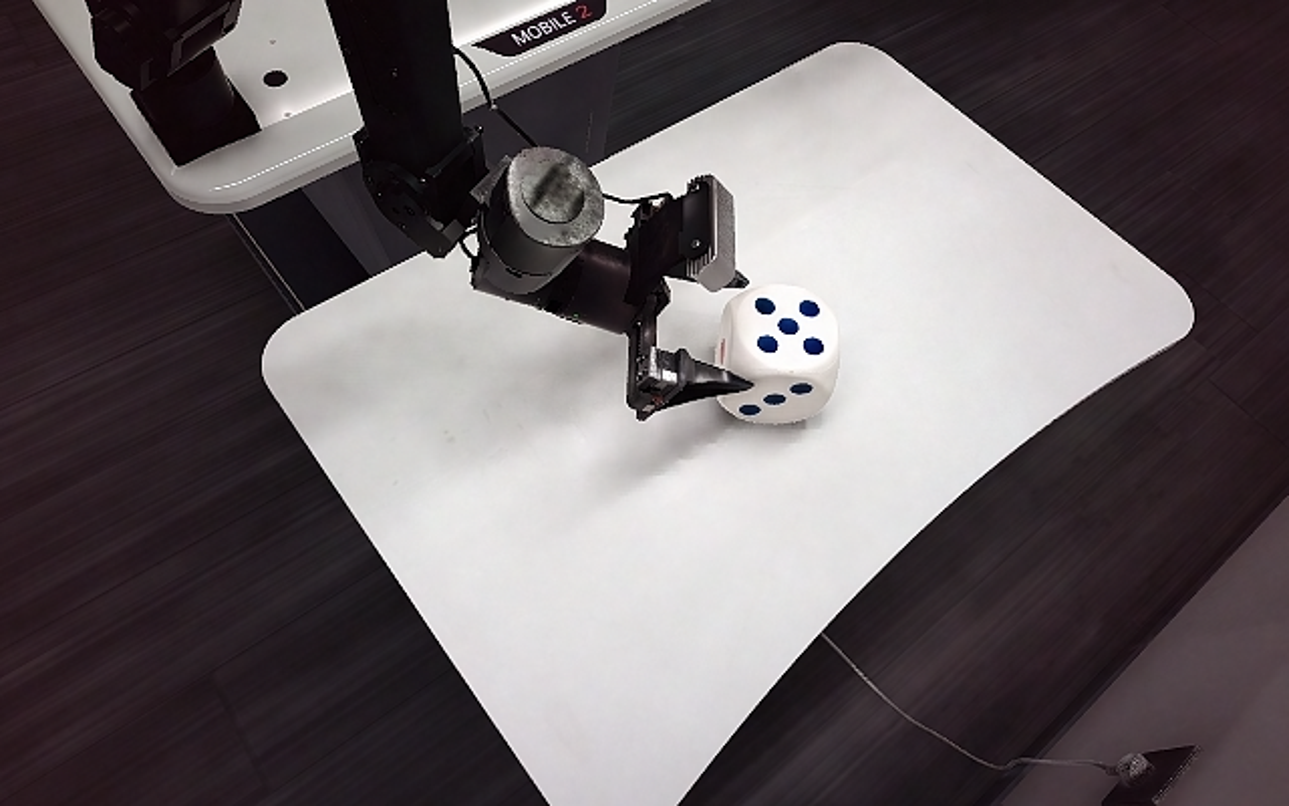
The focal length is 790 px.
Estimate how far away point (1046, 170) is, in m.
1.780
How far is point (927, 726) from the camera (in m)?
1.171
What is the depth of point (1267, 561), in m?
1.150
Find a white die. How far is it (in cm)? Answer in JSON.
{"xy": [782, 337], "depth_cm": 57.2}
